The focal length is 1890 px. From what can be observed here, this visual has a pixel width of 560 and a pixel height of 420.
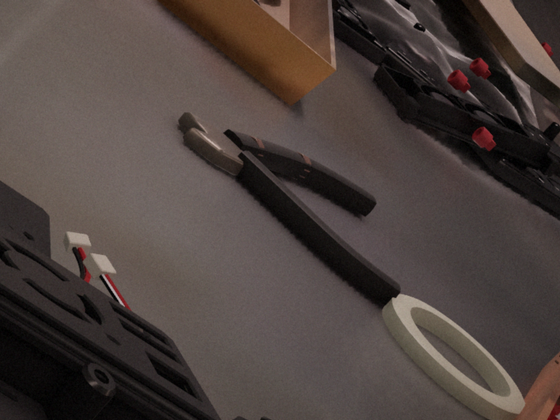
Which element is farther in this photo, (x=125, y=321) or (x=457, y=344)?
(x=457, y=344)

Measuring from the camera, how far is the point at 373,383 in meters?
0.767

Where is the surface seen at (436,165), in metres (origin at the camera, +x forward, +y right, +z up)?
(1.251, 0.104, 0.030)

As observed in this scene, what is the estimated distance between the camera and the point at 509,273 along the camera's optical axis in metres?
1.128

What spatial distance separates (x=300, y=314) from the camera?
775 mm

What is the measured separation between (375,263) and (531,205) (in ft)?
1.542

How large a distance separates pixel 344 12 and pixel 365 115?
223mm

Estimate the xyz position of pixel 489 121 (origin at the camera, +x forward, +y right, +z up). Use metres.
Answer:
(1.344, 0.149, 0.063)

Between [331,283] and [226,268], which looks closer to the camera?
[226,268]

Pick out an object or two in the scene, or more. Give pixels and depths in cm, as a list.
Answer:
- finished housing (429, 107): 131.7 cm
- tape roll (510, 402): 85.3 cm

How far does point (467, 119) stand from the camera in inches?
52.55

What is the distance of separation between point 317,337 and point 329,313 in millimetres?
40

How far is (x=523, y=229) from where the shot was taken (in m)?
1.276

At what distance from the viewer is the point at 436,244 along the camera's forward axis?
1058 mm

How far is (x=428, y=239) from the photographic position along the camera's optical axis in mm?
1053

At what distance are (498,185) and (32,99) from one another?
25.34 inches

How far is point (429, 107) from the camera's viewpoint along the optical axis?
1.317 meters

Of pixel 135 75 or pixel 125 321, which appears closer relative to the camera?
pixel 125 321
